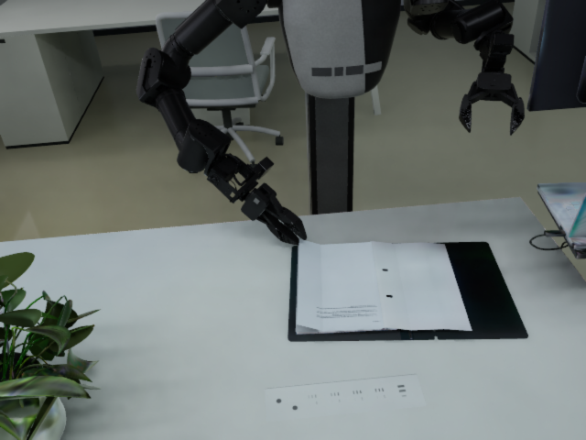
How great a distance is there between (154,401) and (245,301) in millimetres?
311

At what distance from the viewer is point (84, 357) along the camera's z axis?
1175 millimetres

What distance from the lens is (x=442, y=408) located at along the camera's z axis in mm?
1035

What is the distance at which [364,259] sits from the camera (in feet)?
4.499

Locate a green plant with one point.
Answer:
[23,410]

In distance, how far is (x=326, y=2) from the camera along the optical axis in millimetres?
1331

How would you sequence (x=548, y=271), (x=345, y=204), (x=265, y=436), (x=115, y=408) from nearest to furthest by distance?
(x=265, y=436) → (x=115, y=408) → (x=548, y=271) → (x=345, y=204)

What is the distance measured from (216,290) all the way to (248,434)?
39.9 cm

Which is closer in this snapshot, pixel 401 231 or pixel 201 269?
pixel 201 269

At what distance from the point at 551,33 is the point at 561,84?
0.106 m

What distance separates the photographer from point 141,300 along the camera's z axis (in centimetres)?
131.1

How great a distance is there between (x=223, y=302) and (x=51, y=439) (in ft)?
1.461

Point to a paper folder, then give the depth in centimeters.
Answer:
(343, 300), 126.3 centimeters

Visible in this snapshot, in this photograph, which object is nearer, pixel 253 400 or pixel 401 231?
pixel 253 400

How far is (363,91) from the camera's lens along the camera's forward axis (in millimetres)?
1493

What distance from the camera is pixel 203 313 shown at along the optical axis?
1267 mm

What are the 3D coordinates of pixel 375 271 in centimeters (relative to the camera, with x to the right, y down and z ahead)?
(19.5, 12.2, 132.9)

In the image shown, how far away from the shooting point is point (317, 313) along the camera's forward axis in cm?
123.0

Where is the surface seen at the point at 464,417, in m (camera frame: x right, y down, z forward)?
(0.309, 0.355, 1.017)
